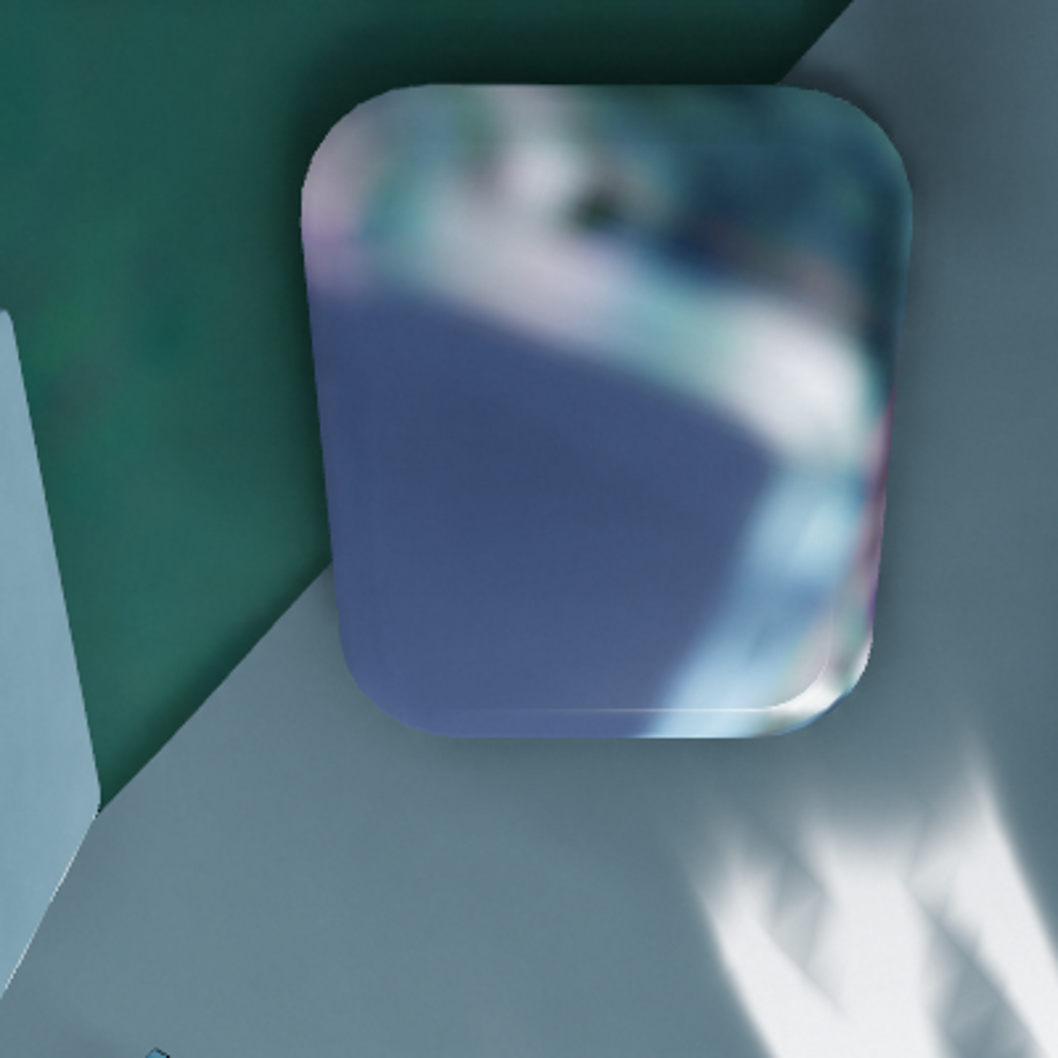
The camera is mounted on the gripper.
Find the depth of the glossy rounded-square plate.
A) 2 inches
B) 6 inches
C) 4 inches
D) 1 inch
C)
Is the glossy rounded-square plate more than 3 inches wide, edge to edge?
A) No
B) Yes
A)
